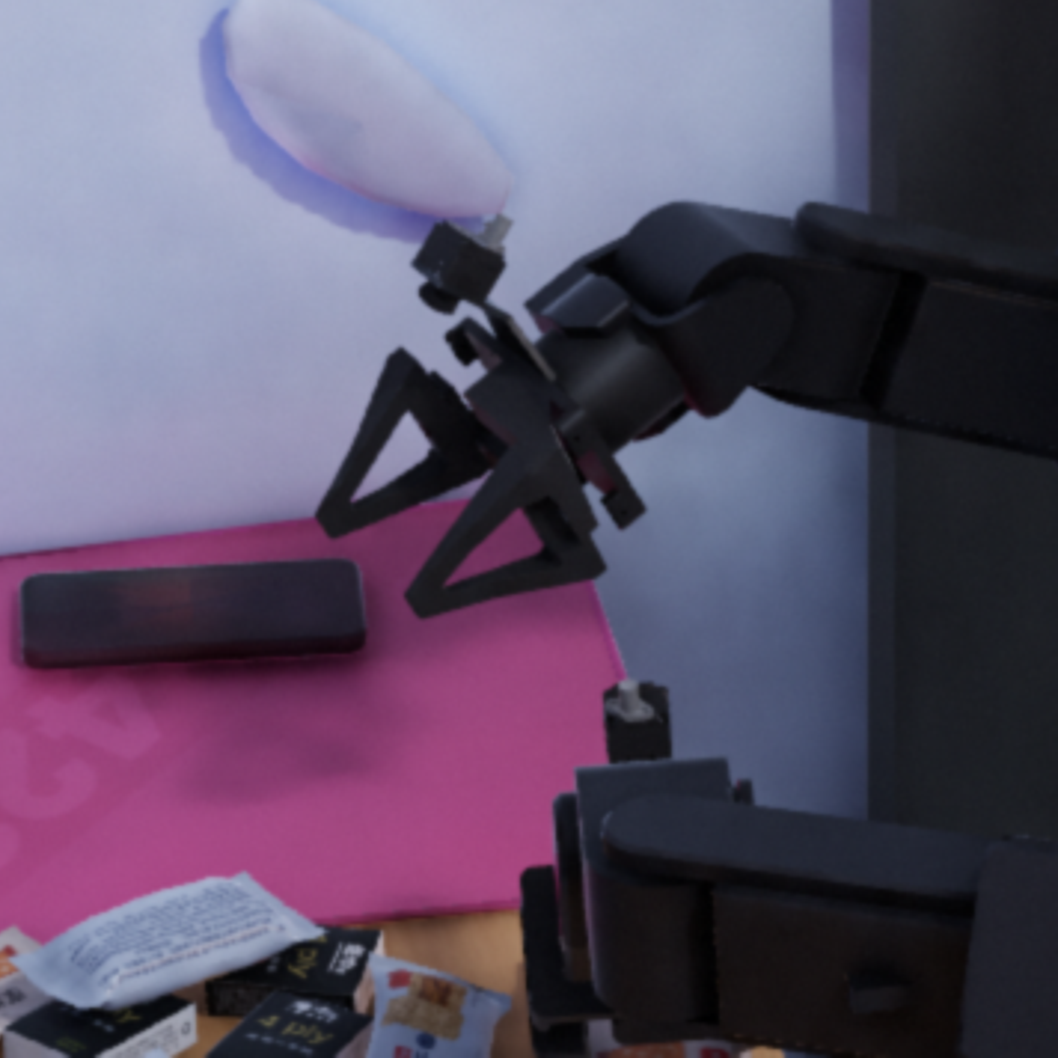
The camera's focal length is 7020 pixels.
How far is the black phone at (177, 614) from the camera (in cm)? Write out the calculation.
True span ≈ 15.4 cm
Endpoints: (21, 623), (365, 605)
Apparent span = sqrt((365 - 21)^2 + (623 - 605)^2) = 344 px
Depth = focal length * true span / apparent span = 7020 * 15.4 / 344 = 314.3 cm
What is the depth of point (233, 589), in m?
3.150
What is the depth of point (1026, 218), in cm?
316.4
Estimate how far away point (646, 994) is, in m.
2.567
